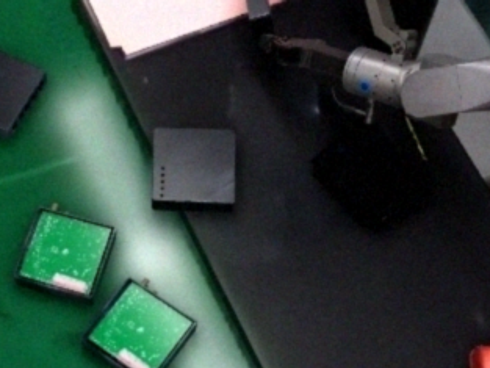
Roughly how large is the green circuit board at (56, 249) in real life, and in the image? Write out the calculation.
Physical span: about 9.8 cm
Edges: (31, 241), (99, 263)
Span in the image = sqrt((99 - 31)^2 + (263 - 241)^2) = 71 px
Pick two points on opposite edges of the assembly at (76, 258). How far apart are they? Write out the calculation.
Physical span: about 11.9 cm
Edges: (25, 244), (106, 267)
Span in the image = sqrt((106 - 25)^2 + (267 - 244)^2) = 84 px
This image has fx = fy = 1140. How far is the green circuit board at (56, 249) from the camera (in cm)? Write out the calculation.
Distance = focal length * physical span / span in the image = 1140 * 9.8 / 71 = 157.4 cm
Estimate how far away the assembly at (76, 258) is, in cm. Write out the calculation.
Distance = focal length * physical span / span in the image = 1140 * 11.9 / 84 = 161.5 cm
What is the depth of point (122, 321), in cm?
149.7
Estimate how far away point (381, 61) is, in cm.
138.0
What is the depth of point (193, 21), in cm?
163.2
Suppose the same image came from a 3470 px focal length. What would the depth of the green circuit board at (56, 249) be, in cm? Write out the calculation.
Distance = focal length * physical span / span in the image = 3470 * 9.8 / 71 = 479.0 cm
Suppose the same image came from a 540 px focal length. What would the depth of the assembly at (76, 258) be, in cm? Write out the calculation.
Distance = focal length * physical span / span in the image = 540 * 11.9 / 84 = 76.5 cm
